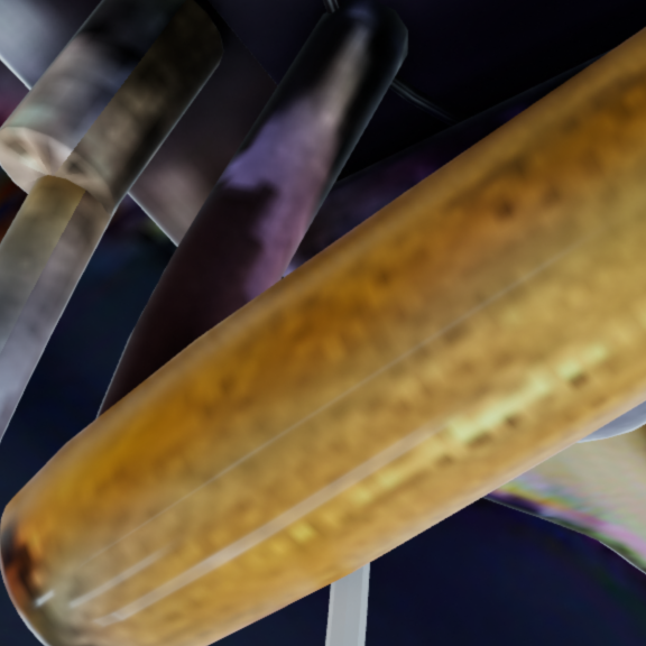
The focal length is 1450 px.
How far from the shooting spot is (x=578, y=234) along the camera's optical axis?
107 millimetres

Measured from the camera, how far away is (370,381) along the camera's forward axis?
11.2 cm

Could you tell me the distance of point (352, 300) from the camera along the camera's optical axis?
0.114 meters

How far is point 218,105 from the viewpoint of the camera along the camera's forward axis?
19.7 cm

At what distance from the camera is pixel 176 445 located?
4.66 inches

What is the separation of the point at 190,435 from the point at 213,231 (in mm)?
46

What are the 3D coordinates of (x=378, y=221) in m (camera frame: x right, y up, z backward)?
(0.004, 0.008, -0.118)

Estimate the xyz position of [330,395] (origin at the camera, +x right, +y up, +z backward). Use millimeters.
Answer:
(1, -6, -113)

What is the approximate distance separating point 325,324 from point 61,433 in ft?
0.573

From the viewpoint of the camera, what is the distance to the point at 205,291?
0.154m

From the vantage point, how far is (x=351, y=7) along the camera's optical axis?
0.605ft

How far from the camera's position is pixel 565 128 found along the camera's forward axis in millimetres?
110

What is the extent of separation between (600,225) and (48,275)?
0.083 m

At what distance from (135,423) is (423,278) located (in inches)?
1.12

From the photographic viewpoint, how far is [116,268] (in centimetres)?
26.5

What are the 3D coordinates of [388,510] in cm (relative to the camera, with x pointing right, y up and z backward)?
(0.5, -1.5, -11.6)
